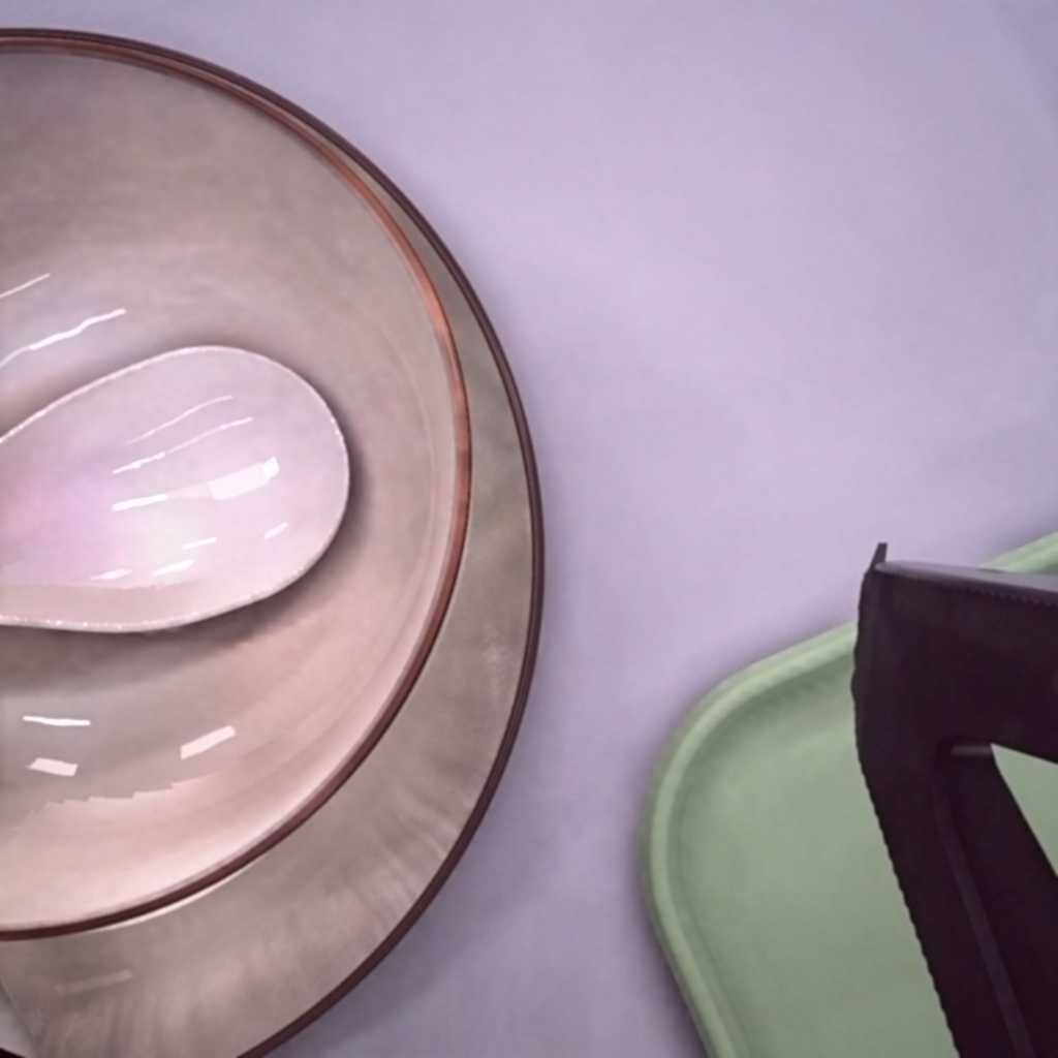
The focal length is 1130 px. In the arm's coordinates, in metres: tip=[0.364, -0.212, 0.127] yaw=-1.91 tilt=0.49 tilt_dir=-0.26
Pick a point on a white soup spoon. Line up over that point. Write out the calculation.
White soup spoon: at (155, 505)
Spot straight below the gripper: (498, 652)
Error right in the picture ≈ -0.057 m
Error up in the picture ≈ 0.024 m
Picture right, in the arm's axes = (cos(yaw), sin(yaw)) = (cos(-1.91), sin(-1.91)) = (-0.333, -0.943)
Picture up, in the arm's axes = (-sin(yaw), cos(yaw)) = (0.943, -0.333)
Move = error right · picture right + error up · picture up = -0.057 · (-0.333, -0.943) + 0.024 · (0.943, -0.333) = (0.042, 0.046) m
New position = tip + move = (0.364, -0.212) + (0.042, 0.046) = (0.406, -0.166) m
Distance to move = √(0.042² + 0.046²) = 0.062 m
Lined up before moving (within 0.02 m)? 0.062 ≥ 0.02, so no
